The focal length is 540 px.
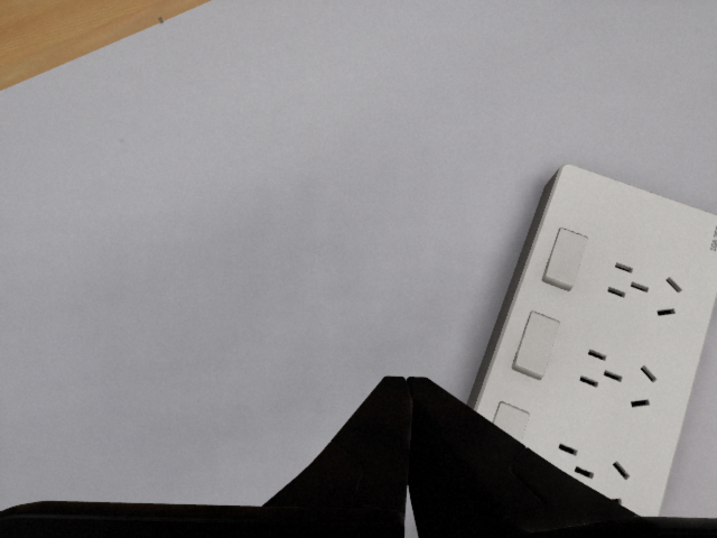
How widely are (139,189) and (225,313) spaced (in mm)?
89

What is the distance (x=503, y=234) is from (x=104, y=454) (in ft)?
0.76

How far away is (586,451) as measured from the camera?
235 mm

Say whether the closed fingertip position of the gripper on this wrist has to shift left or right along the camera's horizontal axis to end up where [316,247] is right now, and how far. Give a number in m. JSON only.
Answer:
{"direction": "left", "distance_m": 0.031}

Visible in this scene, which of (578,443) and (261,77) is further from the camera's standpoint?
(261,77)

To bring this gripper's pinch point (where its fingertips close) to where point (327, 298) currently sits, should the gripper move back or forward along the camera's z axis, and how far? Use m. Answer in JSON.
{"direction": "forward", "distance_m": 0.176}

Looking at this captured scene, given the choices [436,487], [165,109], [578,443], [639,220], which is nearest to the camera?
[436,487]

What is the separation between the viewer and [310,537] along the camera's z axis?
0.106 ft

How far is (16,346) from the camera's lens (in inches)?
11.10

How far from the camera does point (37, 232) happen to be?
298 millimetres

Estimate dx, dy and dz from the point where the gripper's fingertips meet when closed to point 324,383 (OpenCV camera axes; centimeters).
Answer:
(-2.6, 3.1, 16.5)

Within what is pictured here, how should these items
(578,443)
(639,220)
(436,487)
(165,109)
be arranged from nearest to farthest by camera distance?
1. (436,487)
2. (578,443)
3. (639,220)
4. (165,109)

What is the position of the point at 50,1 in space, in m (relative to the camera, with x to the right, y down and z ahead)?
(-0.207, -0.180, 0.362)

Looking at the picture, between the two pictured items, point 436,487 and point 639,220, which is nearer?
point 436,487

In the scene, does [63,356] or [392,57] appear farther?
[392,57]

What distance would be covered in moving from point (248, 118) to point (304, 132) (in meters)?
0.03

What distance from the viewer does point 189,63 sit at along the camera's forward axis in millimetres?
323

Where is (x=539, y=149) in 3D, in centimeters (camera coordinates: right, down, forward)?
(10.1, -6.7, 30.1)

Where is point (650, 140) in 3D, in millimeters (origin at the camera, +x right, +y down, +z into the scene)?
(163, -71, 299)

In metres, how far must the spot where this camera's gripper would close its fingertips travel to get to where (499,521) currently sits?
0.05

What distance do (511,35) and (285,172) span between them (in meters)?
0.16

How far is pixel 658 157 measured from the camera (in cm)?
29.7

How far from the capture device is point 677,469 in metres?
0.26

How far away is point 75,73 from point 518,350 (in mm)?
298

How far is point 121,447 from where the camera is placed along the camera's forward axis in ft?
0.88

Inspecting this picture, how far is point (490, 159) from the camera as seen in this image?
300mm

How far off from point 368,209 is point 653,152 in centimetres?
16.1
